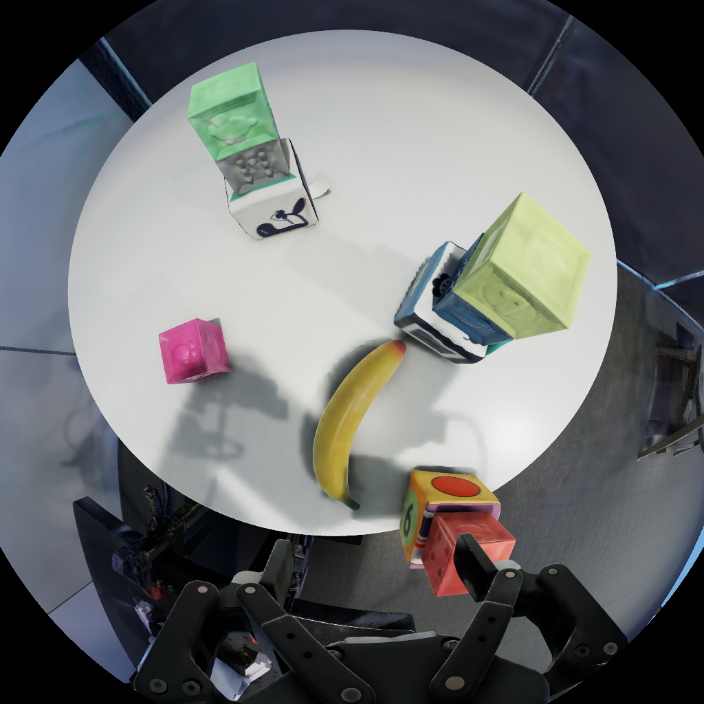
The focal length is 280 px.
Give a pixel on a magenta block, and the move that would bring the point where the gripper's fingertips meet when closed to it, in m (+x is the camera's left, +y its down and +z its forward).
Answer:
(194, 340), offset (0.167, -0.116, 0.113)

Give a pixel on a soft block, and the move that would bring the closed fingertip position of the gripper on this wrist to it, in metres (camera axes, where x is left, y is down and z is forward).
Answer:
[418,314], offset (-0.039, -0.134, 0.084)

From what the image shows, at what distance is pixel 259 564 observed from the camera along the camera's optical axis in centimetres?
57.2

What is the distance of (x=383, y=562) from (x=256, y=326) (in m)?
1.196

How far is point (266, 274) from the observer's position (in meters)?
0.295

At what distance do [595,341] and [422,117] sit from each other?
41.9cm

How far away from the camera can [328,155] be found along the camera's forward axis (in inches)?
12.02

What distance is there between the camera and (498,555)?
0.494 feet

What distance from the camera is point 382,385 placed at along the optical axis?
0.261 m

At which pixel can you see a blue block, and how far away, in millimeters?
[469,318], 183 millimeters

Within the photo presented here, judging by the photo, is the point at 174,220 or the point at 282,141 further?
the point at 174,220

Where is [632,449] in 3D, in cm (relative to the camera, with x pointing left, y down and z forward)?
(-168.0, 58.4, 97.5)

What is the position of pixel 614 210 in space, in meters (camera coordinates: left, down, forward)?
(-1.162, -0.624, 0.711)

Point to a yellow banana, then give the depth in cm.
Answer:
[346,403], 25.0 cm

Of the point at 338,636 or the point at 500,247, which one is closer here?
the point at 500,247

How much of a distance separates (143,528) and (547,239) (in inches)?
71.84

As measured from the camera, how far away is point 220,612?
0.061 m

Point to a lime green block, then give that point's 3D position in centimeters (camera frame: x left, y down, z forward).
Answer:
(513, 289), at (-7.9, -3.1, 11.8)

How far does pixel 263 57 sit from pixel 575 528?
88.51 inches

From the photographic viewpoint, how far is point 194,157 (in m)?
0.310

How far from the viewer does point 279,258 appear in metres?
0.296

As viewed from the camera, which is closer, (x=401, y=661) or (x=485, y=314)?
(x=401, y=661)
